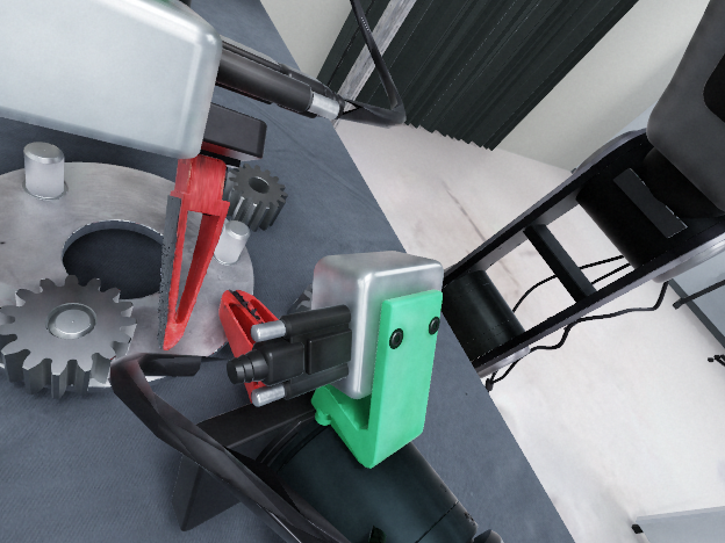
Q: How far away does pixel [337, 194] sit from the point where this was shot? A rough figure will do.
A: 35 cm
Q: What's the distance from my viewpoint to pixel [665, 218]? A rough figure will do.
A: 44 cm
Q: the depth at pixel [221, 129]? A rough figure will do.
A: 12 cm
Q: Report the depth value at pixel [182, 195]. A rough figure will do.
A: 13 cm
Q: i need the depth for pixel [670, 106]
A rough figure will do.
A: 37 cm
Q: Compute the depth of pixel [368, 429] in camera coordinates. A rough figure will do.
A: 12 cm
